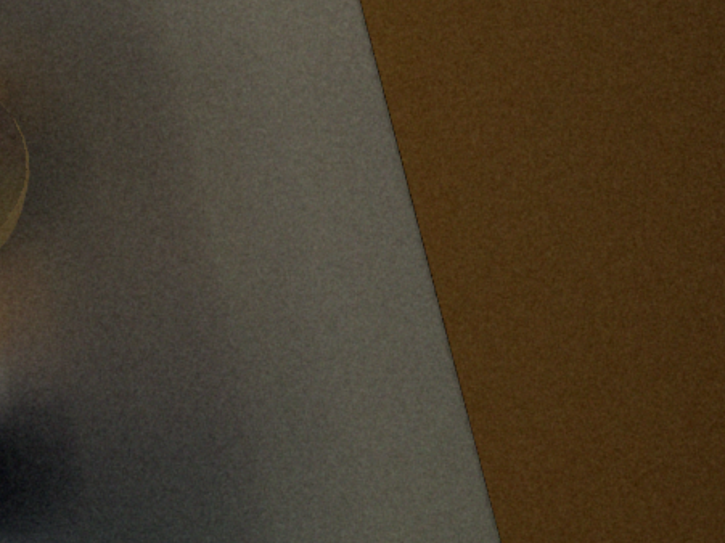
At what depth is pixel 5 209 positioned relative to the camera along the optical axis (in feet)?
1.241

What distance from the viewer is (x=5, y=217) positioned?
378 mm

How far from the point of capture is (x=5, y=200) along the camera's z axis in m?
0.379

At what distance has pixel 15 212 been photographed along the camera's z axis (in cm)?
38.1
